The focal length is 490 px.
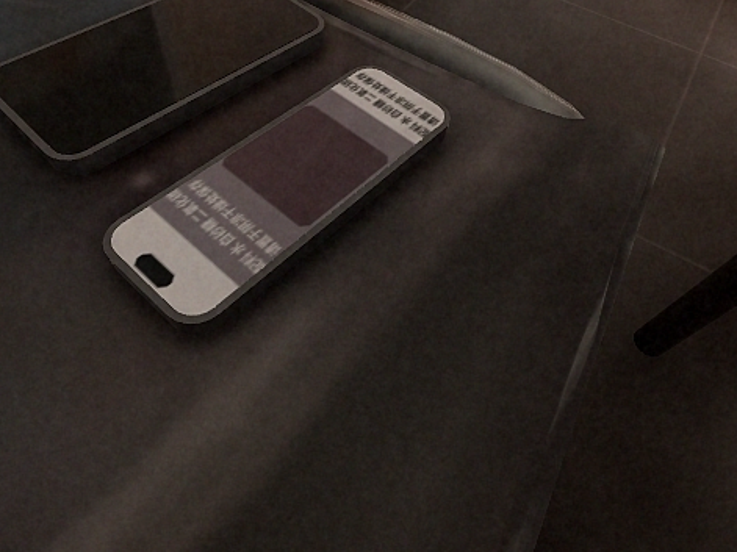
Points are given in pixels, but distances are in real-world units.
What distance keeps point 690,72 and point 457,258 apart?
3.774 feet

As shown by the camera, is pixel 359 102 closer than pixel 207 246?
No

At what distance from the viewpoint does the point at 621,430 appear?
62.3 cm

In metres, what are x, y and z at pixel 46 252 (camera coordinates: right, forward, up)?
(-0.120, 0.181, 0.009)

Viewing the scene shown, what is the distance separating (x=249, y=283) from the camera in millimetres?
171

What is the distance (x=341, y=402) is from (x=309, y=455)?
0.064 ft

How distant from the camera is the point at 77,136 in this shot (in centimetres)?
19.9

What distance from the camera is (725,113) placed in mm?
983

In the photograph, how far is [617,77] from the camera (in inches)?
39.91

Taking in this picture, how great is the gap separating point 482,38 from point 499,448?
1068 millimetres

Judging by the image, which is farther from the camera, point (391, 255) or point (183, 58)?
point (183, 58)

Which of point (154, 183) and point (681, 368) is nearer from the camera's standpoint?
point (154, 183)

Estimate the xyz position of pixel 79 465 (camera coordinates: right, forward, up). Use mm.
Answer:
(-86, 145, -56)

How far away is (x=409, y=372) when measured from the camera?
0.558ft

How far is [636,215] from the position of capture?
0.745ft

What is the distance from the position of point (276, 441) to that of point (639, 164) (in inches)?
8.14

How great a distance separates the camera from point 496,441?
0.527 feet
